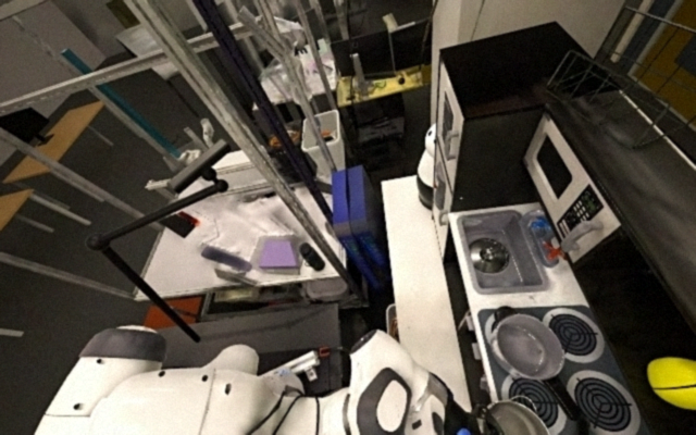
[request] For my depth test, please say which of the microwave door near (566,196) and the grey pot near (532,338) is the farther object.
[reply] The grey pot
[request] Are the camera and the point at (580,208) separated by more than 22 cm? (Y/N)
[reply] Y
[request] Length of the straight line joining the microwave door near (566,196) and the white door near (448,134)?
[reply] 27.4 cm
